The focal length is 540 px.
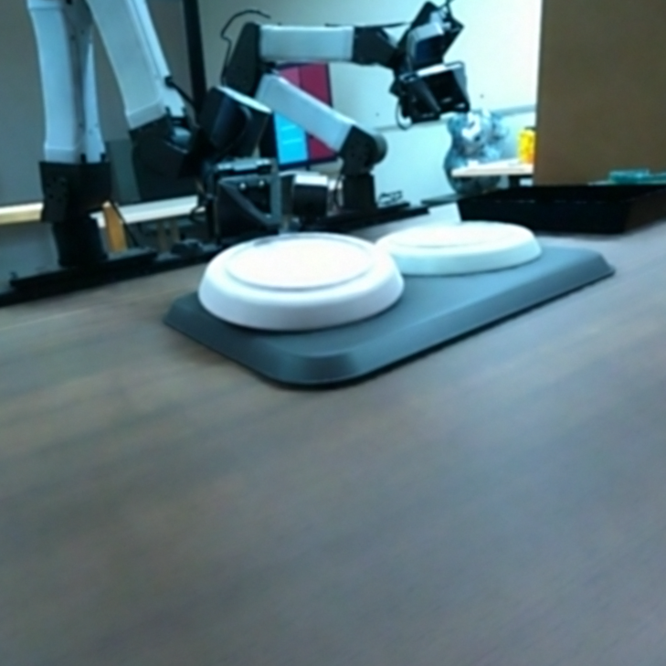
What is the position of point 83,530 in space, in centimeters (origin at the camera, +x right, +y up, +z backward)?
(-11.4, -8.9, -24.3)

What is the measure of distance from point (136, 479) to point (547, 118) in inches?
49.46

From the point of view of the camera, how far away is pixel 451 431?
0.297 metres

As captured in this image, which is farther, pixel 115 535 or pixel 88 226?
pixel 88 226

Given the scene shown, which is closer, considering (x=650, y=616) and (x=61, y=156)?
(x=650, y=616)

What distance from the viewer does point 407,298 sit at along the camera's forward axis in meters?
0.475

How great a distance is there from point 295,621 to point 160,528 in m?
0.083

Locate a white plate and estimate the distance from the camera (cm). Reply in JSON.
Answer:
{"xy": [252, 277], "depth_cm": 45.4}

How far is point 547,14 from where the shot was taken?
3.827 feet

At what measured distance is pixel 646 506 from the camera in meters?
0.230

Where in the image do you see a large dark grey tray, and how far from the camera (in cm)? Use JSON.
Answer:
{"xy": [361, 346], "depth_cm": 37.8}

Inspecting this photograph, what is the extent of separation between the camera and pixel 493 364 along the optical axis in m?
0.374

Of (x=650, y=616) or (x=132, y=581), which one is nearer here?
(x=650, y=616)

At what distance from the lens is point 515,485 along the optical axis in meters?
0.249

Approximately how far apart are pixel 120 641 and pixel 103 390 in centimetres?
23.6

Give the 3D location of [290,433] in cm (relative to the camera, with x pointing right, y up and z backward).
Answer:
(-2.5, -5.7, -31.0)

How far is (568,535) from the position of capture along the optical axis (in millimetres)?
218

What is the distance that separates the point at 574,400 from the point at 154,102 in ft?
1.803

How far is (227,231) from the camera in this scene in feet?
1.921

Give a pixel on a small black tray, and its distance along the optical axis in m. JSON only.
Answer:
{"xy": [533, 209], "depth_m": 0.775}
